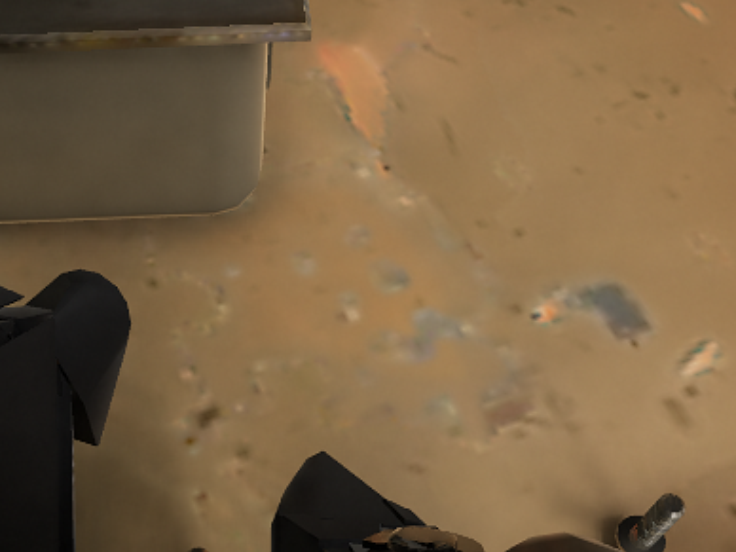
- the move, not forward, that aims the claw at point (118, 38)?
(A) left by 1.0 centimetres / up by 5.9 centimetres (B) left by 1.0 centimetres / down by 5.9 centimetres
- (A)
- the move, not forward, that aims the claw at point (124, 14)?
(A) left by 1.0 centimetres / down by 6.3 centimetres (B) left by 1.0 centimetres / up by 6.3 centimetres
- (B)
- In the approach direction, what's the distance between the fingertips and point (124, 14)?
- 1.8 centimetres
